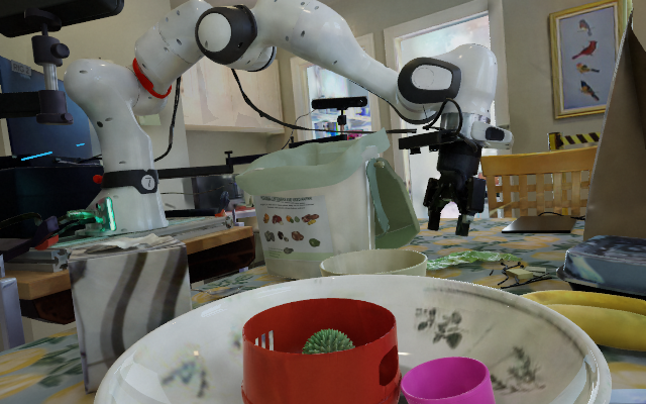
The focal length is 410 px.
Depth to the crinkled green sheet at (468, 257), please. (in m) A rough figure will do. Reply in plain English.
Close to 0.75 metres.

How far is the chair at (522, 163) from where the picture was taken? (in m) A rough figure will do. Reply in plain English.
Close to 1.60 metres.

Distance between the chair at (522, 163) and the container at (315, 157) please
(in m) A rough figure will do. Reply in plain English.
1.08 metres

